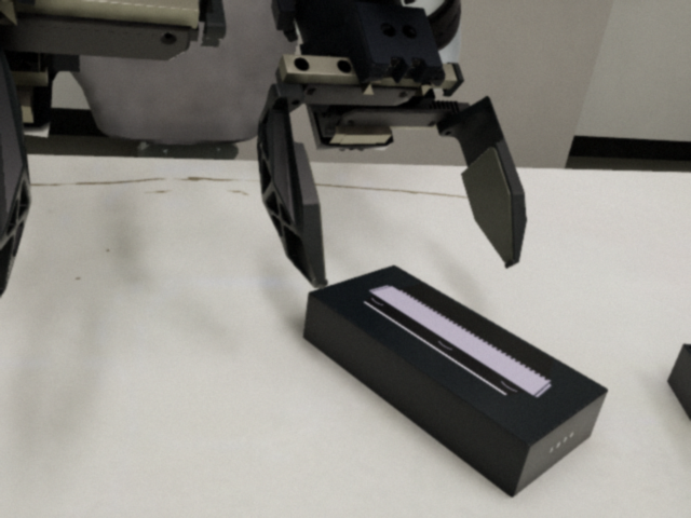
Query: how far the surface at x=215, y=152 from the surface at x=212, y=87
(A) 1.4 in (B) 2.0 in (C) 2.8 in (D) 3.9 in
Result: C
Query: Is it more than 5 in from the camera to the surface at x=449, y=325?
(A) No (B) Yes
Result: B
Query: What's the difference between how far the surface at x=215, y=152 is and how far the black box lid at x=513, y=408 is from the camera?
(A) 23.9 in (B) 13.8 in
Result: B
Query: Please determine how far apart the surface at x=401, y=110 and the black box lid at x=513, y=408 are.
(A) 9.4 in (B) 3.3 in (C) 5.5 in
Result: C
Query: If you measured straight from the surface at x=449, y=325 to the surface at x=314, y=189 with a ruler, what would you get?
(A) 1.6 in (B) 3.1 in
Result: B
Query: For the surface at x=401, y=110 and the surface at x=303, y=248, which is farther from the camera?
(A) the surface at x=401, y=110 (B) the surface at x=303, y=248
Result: A
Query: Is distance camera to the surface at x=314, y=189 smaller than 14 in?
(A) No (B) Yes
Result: B
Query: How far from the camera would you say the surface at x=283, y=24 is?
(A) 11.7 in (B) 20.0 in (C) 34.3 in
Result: A
